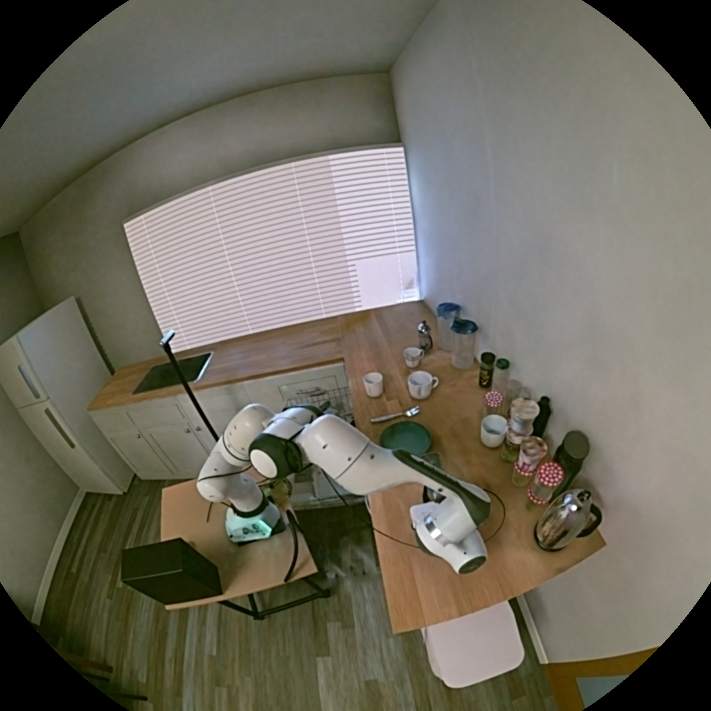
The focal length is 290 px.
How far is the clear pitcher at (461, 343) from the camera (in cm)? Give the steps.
Real size ~ 23.6 cm
Edges: (458, 368), (465, 319)
Apparent size = sqrt((465 - 458)**2 + (368 - 319)**2) = 49 px
Distance = focal length * real size / apparent size = 290 * 23.6 / 49 = 139.7 cm
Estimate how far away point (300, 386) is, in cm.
164.9
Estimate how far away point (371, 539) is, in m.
1.52
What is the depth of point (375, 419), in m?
1.15
